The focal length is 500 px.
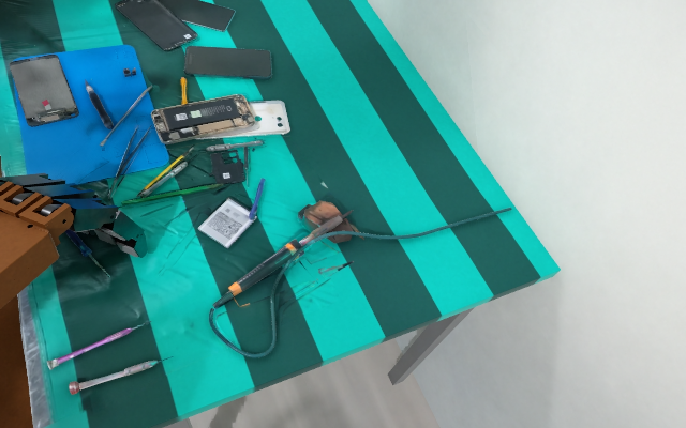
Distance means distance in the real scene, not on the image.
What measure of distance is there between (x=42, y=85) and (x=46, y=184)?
1.066 ft

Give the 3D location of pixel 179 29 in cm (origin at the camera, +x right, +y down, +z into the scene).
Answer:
(-30.3, -34.3, 93.1)

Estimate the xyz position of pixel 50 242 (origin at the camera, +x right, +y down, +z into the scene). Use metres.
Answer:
(-0.284, 0.028, 0.488)

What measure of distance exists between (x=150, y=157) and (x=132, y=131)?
0.201 ft

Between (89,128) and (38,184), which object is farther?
(89,128)

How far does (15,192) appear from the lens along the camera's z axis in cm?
51.2

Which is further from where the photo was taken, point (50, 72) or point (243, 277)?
point (50, 72)

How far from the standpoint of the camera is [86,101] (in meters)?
0.802

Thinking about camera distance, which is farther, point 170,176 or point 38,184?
point 170,176

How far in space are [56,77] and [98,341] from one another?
1.520 ft

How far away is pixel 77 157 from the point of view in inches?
29.15

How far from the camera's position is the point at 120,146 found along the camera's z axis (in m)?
0.765

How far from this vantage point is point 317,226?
0.716 m

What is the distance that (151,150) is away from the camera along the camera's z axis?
77.1 cm

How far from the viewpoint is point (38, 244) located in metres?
0.473

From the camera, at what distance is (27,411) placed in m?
0.939

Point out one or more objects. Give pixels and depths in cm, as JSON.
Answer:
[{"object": "black phone panel", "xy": [152, 15], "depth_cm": 93.9}, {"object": "grey phone screen assembly", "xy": [61, 113], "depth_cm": 77.5}, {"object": "blue repair mat", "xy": [70, 153], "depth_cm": 74.2}, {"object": "opened phone", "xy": [209, 118], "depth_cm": 81.3}]

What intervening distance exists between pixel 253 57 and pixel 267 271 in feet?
1.459
